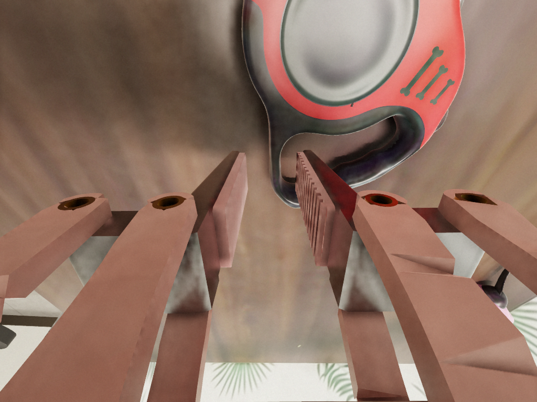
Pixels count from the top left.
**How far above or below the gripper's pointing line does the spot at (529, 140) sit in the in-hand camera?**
Up: 0.008m.

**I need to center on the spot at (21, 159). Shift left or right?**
Left.

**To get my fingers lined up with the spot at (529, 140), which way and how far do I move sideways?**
Right: 0.160m.

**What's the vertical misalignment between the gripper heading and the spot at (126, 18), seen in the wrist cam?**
Up: 0.065m.

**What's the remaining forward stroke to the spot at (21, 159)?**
0.039m.

